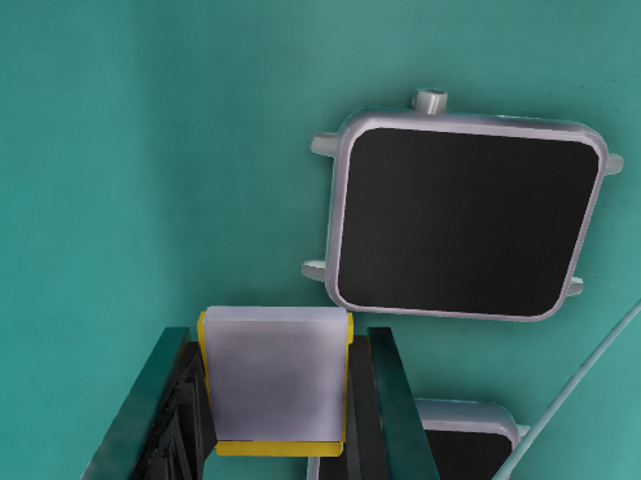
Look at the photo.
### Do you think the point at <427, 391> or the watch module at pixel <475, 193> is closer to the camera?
the watch module at pixel <475, 193>

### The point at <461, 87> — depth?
roughly 3.9 inches

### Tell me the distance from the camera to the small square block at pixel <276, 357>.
roughly 3.2 inches

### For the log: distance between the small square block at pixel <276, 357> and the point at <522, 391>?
roughly 2.9 inches

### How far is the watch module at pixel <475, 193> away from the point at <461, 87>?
roughly 0.8 inches

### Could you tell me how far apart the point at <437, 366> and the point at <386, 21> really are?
roughly 3.0 inches

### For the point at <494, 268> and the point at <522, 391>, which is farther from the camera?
the point at <522, 391>

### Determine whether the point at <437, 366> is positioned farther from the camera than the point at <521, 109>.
yes

